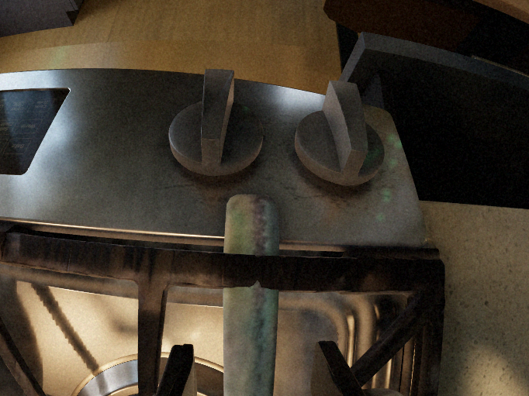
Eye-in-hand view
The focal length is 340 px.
Q: How much does the wrist need to advance for the fingertips to be even with the spatula at 247,360, in inches? No need to be exact.
A: 1 in
Q: The range knob at 219,146 is how far from the camera, in inches? No need to be exact.
A: 6 in
Q: In the wrist cam view, is the range knob at 219,146 up or down from where the gripper points, and by how much, in inches? No need to be exact.
A: 3 in up
Q: so is the range knob at 219,146 left of the tool tip or what
A: yes
